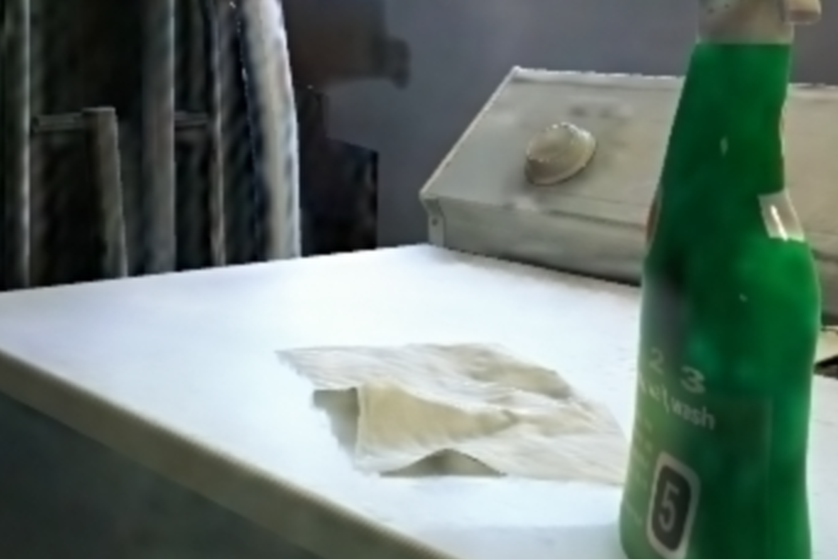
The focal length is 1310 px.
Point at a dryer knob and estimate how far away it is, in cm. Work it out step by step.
Position in the image: (564, 160)
Endpoints: (527, 154), (592, 154)
Span in the image = 592 − 527 = 65 px
Actual span ≈ 5.6 cm
Depth = focal length × actual span ÷ span in the image = 1310 × 5.6 ÷ 65 = 112.9 cm
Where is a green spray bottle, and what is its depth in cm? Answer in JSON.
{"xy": [748, 310], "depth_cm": 43.4}
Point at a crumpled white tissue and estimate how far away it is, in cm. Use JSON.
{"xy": [434, 405], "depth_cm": 67.3}
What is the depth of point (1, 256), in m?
1.36
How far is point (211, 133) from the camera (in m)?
1.43
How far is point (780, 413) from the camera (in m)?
0.44
